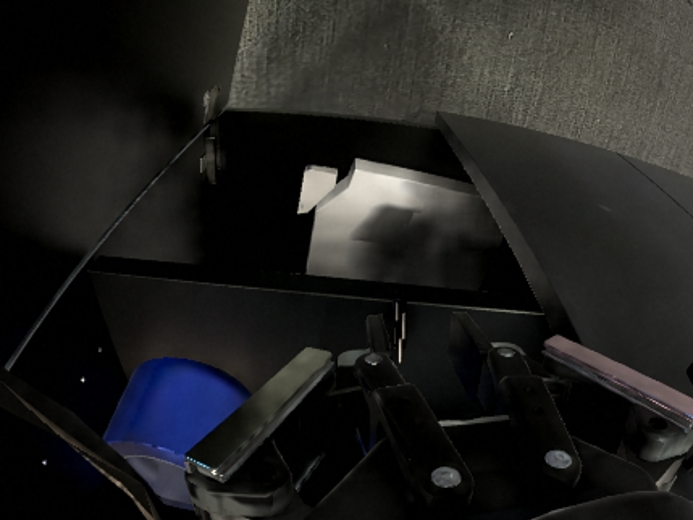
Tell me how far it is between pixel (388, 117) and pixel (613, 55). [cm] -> 42 cm
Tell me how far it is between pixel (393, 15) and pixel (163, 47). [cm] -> 42 cm
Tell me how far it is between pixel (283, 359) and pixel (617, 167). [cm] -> 51 cm
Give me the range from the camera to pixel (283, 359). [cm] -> 27 cm
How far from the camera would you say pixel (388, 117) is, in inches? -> 26 in
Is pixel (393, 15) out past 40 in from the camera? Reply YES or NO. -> NO
